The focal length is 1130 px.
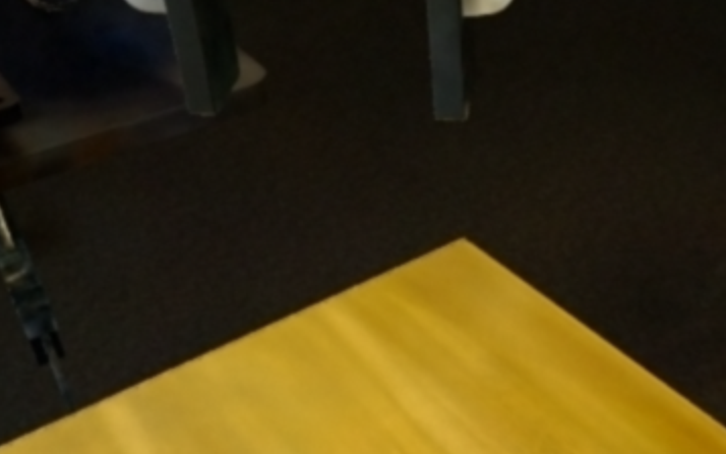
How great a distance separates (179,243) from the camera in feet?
6.664

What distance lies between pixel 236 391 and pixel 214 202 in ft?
5.059

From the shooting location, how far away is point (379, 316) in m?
0.662

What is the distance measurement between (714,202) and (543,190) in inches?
12.09

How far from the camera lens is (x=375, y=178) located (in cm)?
217.8

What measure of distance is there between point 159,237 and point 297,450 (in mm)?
1516

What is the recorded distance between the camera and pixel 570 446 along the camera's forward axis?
1.861 feet

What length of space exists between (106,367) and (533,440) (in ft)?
4.229

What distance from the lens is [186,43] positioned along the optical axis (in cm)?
26.8

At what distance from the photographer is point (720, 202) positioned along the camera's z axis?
2047 millimetres

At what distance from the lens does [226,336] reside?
1806 mm

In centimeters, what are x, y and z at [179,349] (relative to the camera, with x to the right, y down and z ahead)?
(-29.1, 19.4, 178.7)

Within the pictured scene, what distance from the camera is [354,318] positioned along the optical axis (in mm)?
662

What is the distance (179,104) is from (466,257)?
20.5 centimetres

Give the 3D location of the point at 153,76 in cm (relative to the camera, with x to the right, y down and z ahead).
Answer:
(-13.9, -9.9, 75.8)

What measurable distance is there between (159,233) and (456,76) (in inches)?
72.68

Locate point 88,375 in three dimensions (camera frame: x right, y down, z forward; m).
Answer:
(-0.427, 0.231, 1.746)

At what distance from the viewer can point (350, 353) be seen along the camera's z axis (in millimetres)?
636
